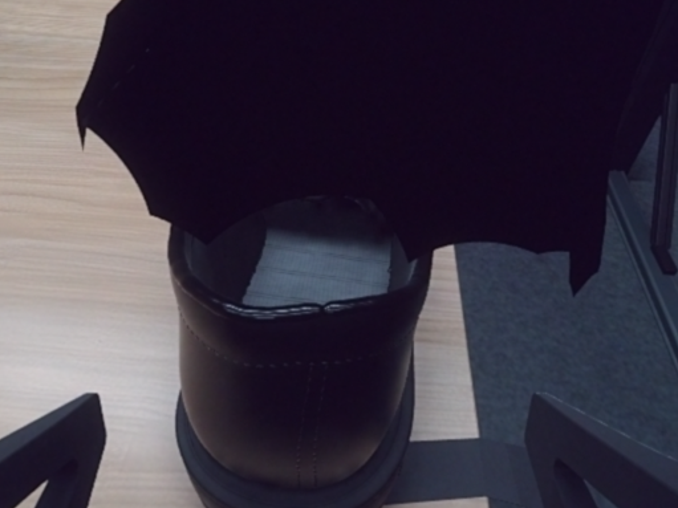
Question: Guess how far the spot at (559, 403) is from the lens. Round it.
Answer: 0.12 metres

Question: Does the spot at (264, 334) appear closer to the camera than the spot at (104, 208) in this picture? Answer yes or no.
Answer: yes

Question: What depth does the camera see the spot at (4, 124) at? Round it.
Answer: 0.33 metres

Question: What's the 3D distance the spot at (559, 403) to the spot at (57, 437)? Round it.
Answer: 0.10 metres

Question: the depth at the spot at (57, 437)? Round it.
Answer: 0.10 metres

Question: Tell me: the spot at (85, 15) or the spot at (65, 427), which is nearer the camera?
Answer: the spot at (65, 427)

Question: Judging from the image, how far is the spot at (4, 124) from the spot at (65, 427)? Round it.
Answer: 0.30 metres

